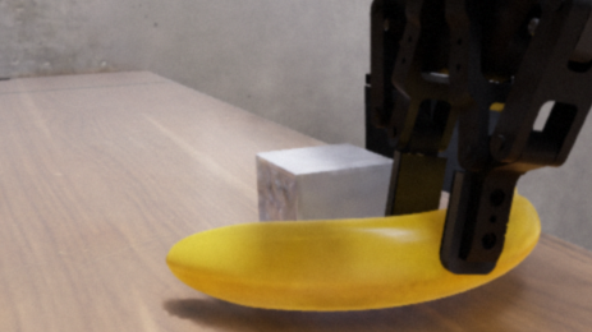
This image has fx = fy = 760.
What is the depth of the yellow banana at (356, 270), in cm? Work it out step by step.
Physical size ≈ 3.5 cm
Endpoints: (350, 218), (362, 310)
Apparent size = √((362 − 350)² + (310 − 218)²) = 93 px
Distance = focal length × physical size ÷ apparent size = 760 × 3.5 ÷ 93 = 28.6 cm
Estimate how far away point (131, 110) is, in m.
0.893
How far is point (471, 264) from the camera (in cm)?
28.2
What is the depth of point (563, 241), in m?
0.394
